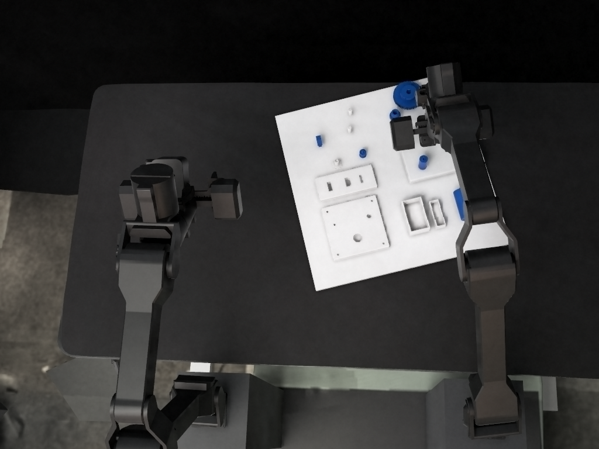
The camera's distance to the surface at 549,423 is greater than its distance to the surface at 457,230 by 0.67 m.
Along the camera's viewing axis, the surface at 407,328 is 1.29 m out.
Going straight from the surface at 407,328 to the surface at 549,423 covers 0.96 m.
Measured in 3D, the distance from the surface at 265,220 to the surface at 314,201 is 0.11 m.
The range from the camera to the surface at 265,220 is 1.38 m.
